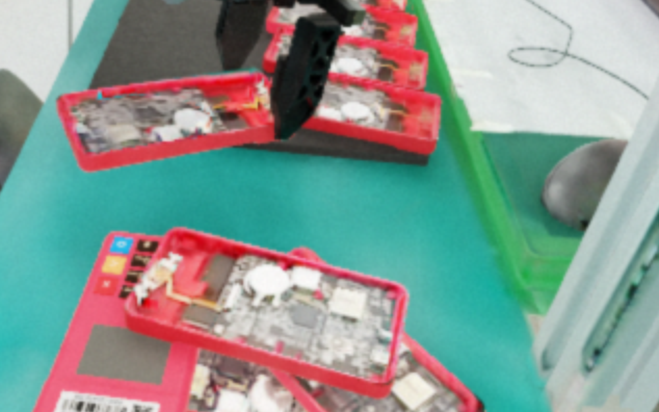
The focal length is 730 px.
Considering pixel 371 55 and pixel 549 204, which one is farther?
pixel 371 55

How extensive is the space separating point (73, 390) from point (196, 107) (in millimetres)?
176

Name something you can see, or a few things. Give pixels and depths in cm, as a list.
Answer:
- white sheet (599, 7): 70.1 cm

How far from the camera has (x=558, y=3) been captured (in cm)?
69.8

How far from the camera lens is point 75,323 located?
1.139 feet

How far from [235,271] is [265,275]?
1.9 cm

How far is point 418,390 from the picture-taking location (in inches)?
13.65

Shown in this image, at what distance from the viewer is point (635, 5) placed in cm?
71.4

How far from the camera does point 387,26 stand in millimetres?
657

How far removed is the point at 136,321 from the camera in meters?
0.337

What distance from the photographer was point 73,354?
1.096 ft

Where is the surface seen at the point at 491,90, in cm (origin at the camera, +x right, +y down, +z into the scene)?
(12.1, -8.8, 55.8)

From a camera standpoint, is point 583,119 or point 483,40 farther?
point 483,40

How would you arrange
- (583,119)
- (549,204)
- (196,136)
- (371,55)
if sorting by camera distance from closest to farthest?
(196,136), (549,204), (583,119), (371,55)

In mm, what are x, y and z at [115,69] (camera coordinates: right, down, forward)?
(-167, -106, 553)

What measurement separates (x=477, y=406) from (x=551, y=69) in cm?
33.8

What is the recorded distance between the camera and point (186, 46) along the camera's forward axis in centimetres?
59.3

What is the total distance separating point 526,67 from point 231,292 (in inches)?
13.62
